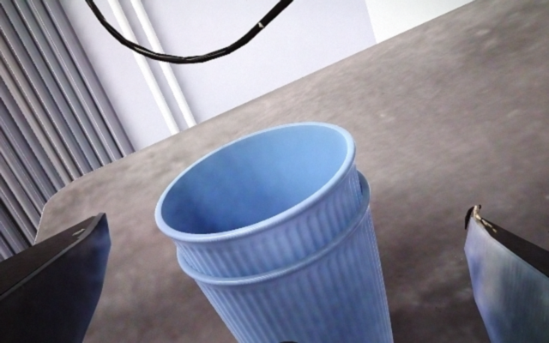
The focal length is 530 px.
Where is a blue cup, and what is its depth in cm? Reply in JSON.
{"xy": [272, 213], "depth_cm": 25.7}
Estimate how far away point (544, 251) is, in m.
0.110
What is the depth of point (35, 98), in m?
1.238
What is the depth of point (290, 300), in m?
0.190
